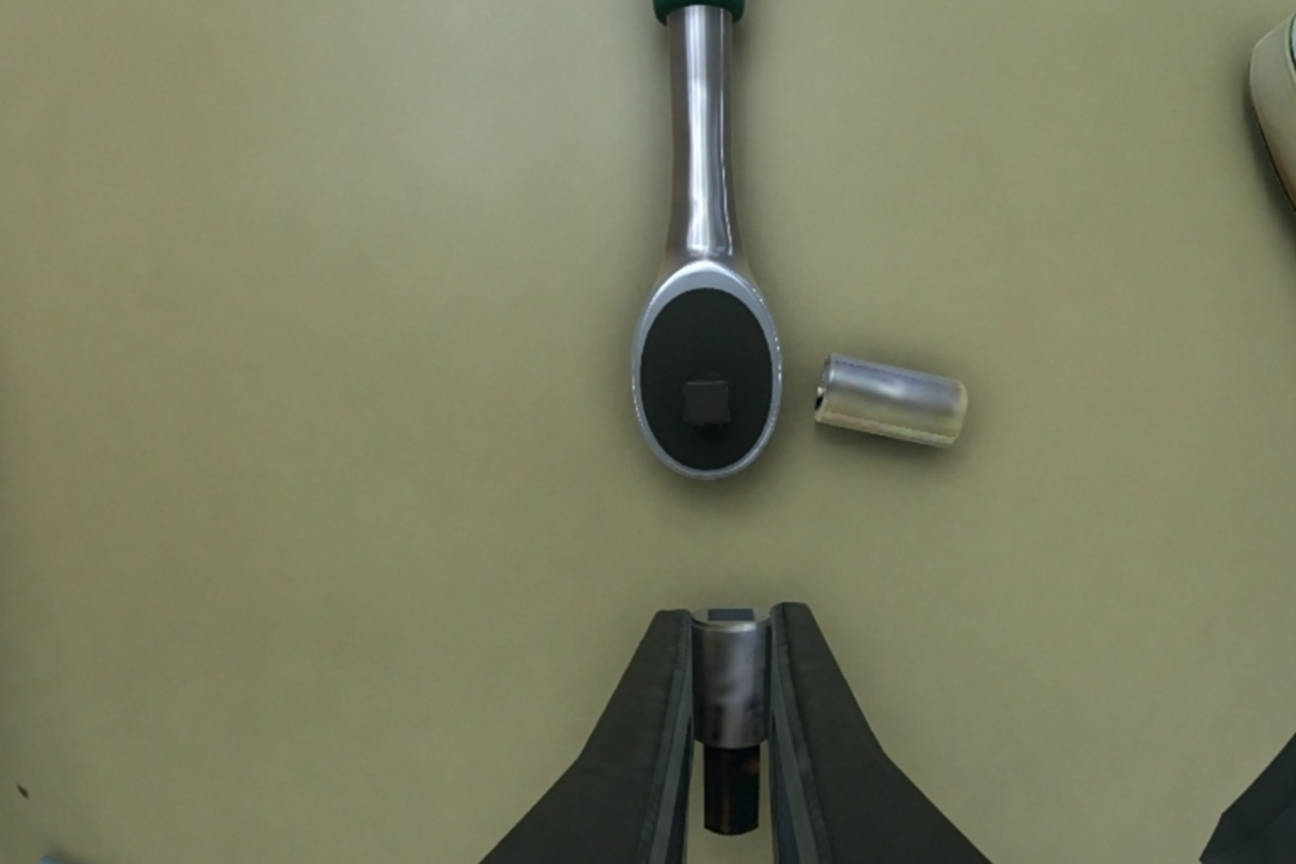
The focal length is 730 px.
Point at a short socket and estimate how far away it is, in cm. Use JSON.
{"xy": [842, 376], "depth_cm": 11.4}
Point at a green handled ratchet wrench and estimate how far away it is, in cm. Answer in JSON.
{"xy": [711, 349], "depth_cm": 11.2}
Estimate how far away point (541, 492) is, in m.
0.124
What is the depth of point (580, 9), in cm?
13.7
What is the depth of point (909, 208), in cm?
13.0
